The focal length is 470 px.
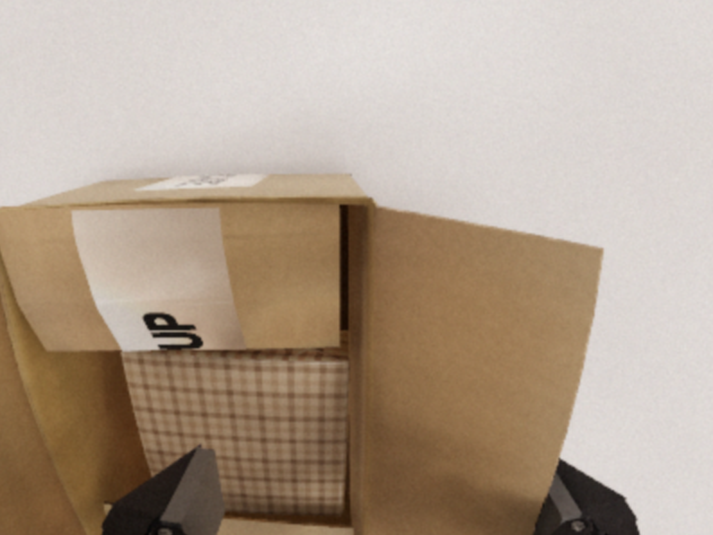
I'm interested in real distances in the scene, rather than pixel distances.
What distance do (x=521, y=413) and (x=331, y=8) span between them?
0.199 metres

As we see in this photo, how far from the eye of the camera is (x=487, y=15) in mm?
211

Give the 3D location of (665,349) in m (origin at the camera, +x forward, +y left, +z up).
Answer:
(0.285, -0.225, -0.063)

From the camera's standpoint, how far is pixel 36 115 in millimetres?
211

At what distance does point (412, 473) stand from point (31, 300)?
154 millimetres

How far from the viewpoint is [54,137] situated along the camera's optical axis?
21.6 cm

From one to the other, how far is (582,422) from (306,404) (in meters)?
0.218

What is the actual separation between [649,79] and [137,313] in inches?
11.56

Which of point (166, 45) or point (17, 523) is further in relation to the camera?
point (166, 45)

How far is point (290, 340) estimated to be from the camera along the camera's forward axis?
0.578ft

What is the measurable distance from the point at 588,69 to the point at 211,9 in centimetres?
20.6

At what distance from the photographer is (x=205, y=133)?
222 mm

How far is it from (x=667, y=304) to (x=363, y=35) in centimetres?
26.4

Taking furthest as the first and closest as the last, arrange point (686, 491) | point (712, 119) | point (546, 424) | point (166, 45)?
point (686, 491) > point (712, 119) > point (166, 45) > point (546, 424)

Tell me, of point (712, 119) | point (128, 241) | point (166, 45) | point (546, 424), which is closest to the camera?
point (546, 424)

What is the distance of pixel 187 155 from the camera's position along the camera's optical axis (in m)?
0.225

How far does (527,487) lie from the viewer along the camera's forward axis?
11.7 centimetres

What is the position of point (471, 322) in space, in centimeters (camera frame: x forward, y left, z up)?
(12.1, -3.1, -1.5)

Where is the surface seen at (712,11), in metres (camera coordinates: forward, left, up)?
(0.210, -0.237, 0.164)

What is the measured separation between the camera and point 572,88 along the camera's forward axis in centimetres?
22.5

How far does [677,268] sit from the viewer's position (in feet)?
0.870

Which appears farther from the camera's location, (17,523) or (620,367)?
(620,367)

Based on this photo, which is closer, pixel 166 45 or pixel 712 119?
pixel 166 45
